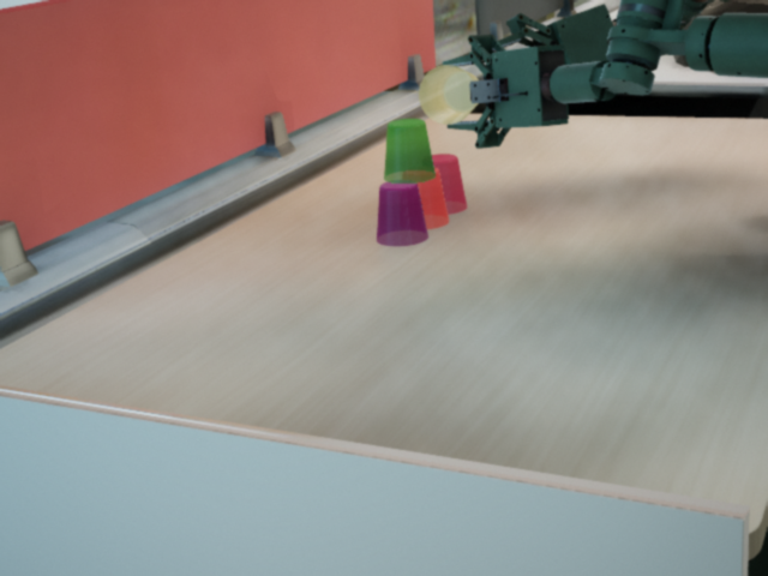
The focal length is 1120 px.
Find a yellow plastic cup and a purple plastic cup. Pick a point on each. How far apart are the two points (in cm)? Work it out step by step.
Yellow plastic cup: pixel (444, 95), depth ≈ 154.8 cm
Purple plastic cup: pixel (403, 204), depth ≈ 160.6 cm
Offset in the image plane ≈ 15.7 cm
Depth offset = 160.6 - 154.8 = 5.8 cm
Distance = √(offset in the image plane² + depth offset²) = √(15.7² + 5.8²) = 16.7 cm
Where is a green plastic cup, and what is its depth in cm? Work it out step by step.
Location: (409, 160)
Edge pixels: (409, 119), (409, 183)
Apparent span = 183 - 119 = 64 px
True span ≈ 9.7 cm
Depth = focal length · true span / apparent span = 1120 · 9.7 / 64 = 169.8 cm
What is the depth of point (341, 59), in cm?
222.4
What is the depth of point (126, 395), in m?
1.209
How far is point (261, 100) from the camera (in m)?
1.973
